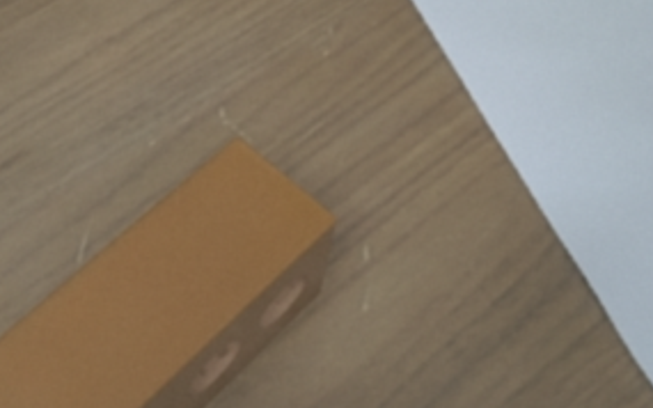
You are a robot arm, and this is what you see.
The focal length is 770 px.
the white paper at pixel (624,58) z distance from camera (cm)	32.0
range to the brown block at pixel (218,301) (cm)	19.8
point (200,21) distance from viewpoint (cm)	31.3
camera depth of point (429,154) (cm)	29.1
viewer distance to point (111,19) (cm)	30.9
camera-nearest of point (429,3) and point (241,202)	point (241,202)
